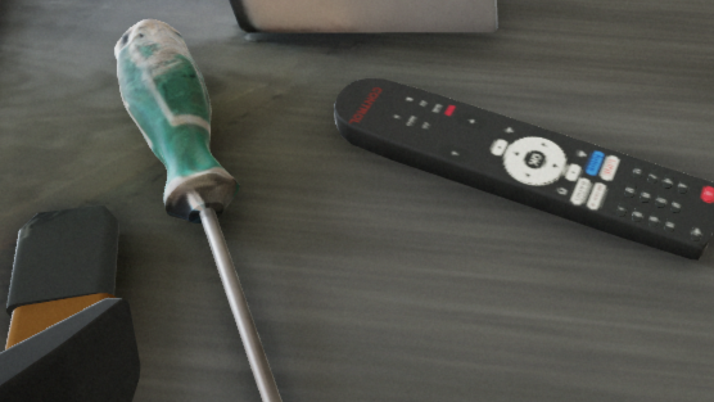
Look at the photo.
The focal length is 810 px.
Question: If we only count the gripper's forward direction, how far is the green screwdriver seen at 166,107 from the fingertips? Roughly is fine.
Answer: It's 22 cm.

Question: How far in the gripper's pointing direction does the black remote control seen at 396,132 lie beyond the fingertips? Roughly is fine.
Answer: Looks like 23 cm.

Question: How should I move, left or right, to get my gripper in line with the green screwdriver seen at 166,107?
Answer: Left, judging by the image.

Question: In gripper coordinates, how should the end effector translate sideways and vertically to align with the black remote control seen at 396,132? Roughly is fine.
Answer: To line the gripper up with the black remote control seen at 396,132 in its own frame, it should move 4 cm to the left and 9 cm down.

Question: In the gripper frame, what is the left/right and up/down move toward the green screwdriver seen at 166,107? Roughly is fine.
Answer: Move 14 cm to the left and 8 cm down.

